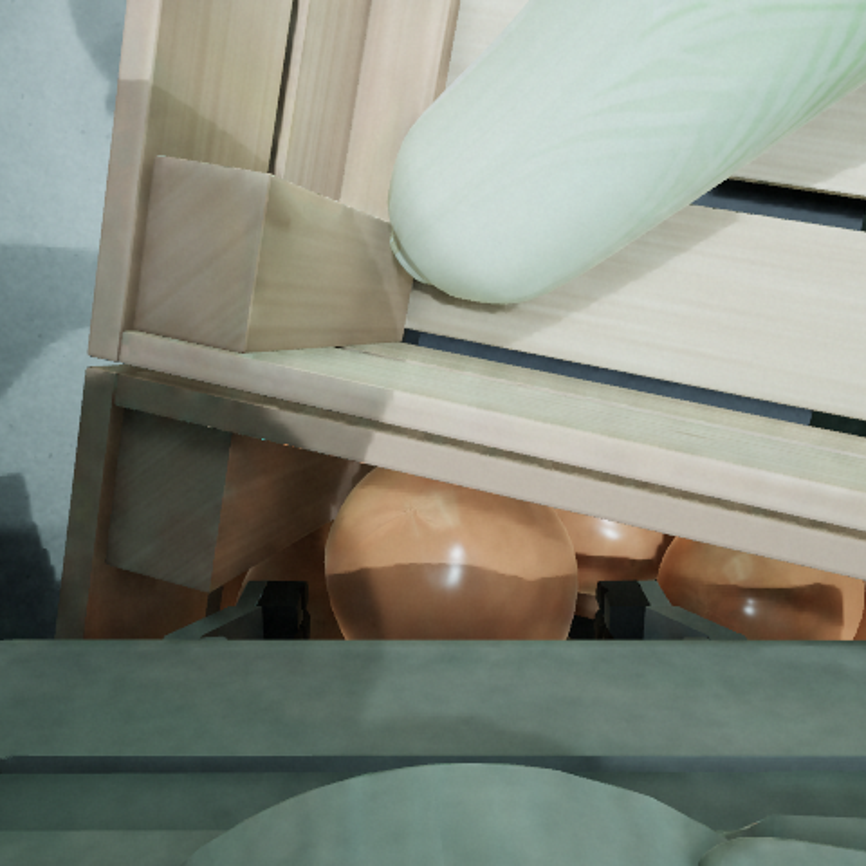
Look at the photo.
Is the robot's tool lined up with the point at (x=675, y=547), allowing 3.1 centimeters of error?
No
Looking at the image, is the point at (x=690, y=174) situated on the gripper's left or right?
Right
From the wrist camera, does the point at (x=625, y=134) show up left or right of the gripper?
Right
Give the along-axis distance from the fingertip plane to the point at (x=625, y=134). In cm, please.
0.6 centimeters
